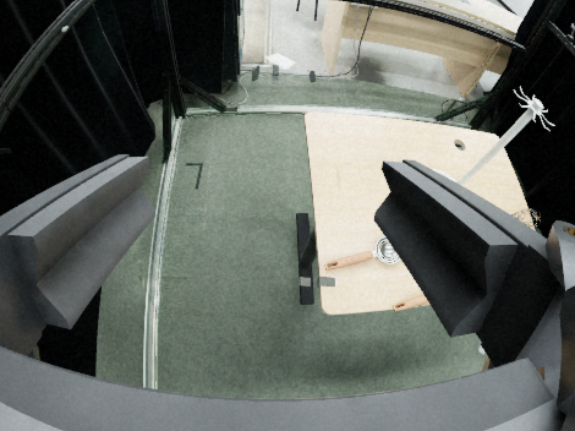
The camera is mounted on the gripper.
* **distance to the point at (301, 125) minus distance to the point at (425, 278):** 165 centimetres
* **distance to the point at (180, 121) minus distance to the point at (116, 326):** 48 centimetres
* **distance to the point at (294, 314) minus distance to the brown-handled kitchen utensil @ (387, 250):** 55 centimetres
* **distance to the point at (200, 277) minus distance to the point at (285, 397):** 19 centimetres
* **3D dist the point at (116, 326) to the brown-handled kitchen utensil @ (387, 250):** 121 centimetres
* **measured distance the point at (294, 314) to the point at (425, 278):** 126 centimetres
* **Distance (the point at (301, 125), the point at (200, 277)):** 105 centimetres
